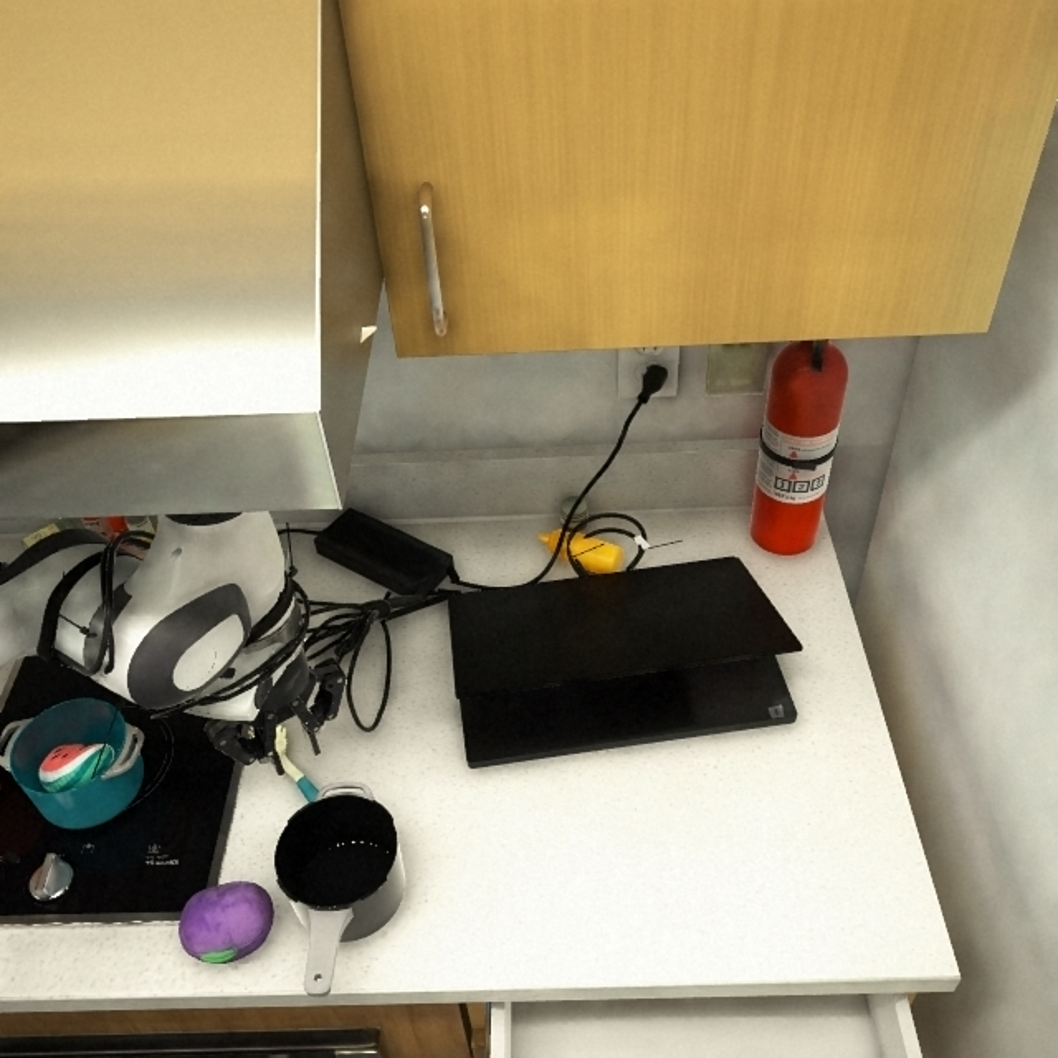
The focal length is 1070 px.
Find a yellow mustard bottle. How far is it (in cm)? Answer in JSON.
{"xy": [614, 556], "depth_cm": 128.9}
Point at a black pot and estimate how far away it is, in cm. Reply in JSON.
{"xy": [366, 888], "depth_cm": 104.0}
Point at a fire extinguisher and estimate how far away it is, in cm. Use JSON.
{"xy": [781, 468], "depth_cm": 123.3}
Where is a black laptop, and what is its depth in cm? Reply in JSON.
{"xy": [700, 663], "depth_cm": 108.3}
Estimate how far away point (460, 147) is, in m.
0.700
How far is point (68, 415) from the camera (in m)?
0.558
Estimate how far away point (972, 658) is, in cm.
108.0
